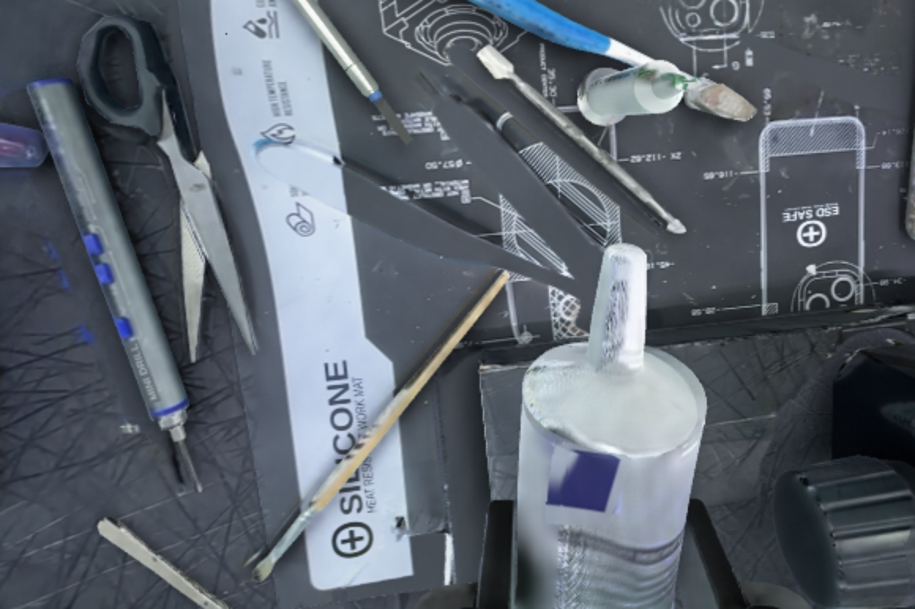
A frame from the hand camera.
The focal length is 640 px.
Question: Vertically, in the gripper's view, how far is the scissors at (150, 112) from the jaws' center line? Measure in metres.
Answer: up: 0.103 meters

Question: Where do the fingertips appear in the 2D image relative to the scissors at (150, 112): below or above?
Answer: below

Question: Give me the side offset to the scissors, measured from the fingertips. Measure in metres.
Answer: left: 0.178 meters

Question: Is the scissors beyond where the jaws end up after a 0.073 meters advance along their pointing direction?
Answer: yes

